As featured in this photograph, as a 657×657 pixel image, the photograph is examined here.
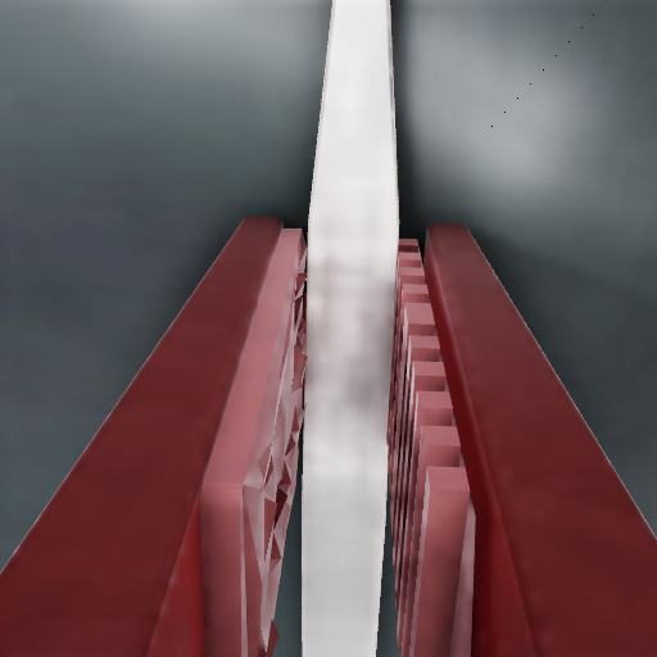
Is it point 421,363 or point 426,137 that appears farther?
point 426,137

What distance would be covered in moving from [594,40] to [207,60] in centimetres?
3.5

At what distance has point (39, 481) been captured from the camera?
0.296 feet

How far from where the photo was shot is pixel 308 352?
76 millimetres

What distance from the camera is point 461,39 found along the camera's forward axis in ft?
0.23

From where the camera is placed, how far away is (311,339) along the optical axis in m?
0.07

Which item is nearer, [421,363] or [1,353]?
[421,363]

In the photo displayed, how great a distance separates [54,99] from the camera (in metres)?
0.07

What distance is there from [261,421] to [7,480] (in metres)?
0.06

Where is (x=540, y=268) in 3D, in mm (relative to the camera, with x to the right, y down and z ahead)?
(21, -6, 77)

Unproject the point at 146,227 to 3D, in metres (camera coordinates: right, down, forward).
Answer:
(-0.018, -0.010, 0.077)

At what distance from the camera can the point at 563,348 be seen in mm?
81

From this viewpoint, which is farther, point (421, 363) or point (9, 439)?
point (9, 439)

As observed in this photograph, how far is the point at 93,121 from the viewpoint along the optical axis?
7.3 cm

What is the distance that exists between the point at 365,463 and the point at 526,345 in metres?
0.03

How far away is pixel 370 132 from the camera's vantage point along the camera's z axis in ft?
0.22

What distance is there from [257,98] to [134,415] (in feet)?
0.13
